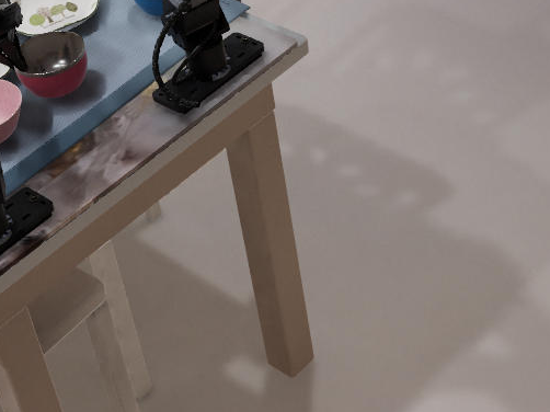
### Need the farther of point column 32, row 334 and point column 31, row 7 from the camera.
point column 31, row 7

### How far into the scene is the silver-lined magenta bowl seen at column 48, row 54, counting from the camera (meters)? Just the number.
2.27

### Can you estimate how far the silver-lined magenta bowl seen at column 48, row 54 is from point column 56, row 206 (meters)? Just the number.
0.33

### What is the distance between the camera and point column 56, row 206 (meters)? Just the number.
2.05

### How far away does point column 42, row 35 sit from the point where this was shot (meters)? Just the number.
2.25

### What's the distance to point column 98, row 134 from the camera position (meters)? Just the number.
2.17

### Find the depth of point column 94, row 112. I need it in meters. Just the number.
2.21

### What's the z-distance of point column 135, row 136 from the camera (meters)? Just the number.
2.15

